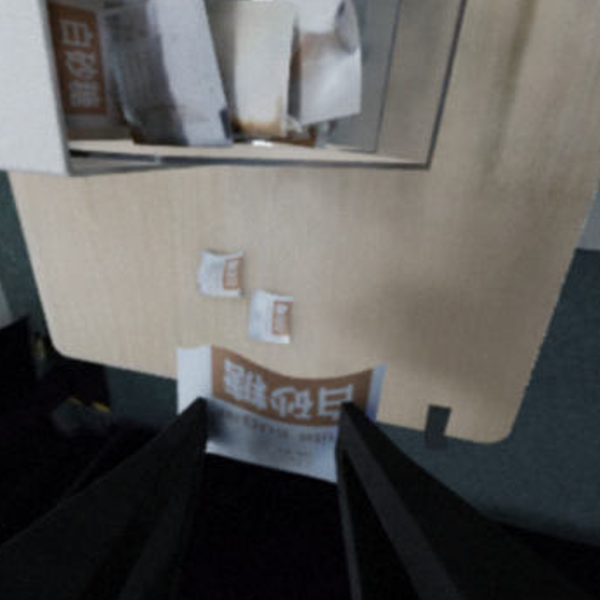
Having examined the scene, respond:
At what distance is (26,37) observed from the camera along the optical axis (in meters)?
0.08

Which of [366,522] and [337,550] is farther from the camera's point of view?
[337,550]

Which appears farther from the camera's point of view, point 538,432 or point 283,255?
point 538,432

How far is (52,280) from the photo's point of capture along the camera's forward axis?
0.43m

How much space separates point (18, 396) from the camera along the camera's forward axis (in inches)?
55.17

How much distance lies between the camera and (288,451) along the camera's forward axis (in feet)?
0.36

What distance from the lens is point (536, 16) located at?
0.811 feet

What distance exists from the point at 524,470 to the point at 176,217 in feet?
4.79

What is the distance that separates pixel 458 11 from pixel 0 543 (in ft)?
5.77

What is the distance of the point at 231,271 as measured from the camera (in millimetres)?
371

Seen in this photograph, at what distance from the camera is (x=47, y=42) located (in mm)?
79

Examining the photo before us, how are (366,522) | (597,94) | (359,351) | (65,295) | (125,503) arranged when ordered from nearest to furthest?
(125,503) → (366,522) → (597,94) → (359,351) → (65,295)

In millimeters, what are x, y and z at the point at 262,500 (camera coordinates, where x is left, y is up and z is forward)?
(149, -706, 1291)

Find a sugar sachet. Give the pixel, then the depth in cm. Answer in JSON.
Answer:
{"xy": [330, 26], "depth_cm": 11.9}

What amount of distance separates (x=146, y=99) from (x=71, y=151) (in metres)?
0.04

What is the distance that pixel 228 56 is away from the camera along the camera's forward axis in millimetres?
119

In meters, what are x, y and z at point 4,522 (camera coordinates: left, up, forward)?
(1.076, -0.796, 1.205)

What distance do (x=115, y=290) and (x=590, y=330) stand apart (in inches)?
48.15
